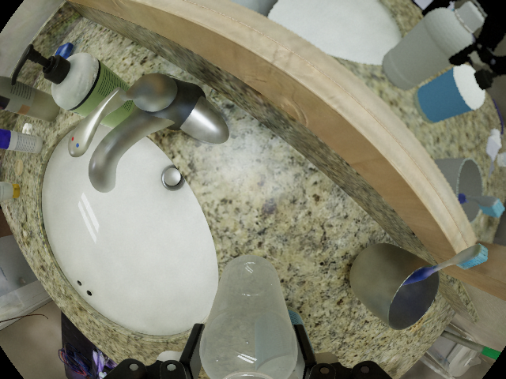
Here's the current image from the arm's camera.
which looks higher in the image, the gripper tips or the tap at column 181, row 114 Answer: In the image, the tap at column 181, row 114 appears higher than the gripper tips.
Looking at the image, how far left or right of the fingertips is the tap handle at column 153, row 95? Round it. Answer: About 0.09 metres left.
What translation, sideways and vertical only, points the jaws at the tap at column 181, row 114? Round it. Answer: 0.08 metres left and 0.18 metres up should do it.
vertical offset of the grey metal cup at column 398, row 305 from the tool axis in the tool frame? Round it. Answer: The up/down move of the end effector in its own frame that lines it up with the grey metal cup at column 398, row 305 is 0.06 metres down.
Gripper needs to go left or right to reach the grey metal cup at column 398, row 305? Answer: My answer: right.
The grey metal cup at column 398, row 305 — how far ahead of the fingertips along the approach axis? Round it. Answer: Roughly 0.07 metres.
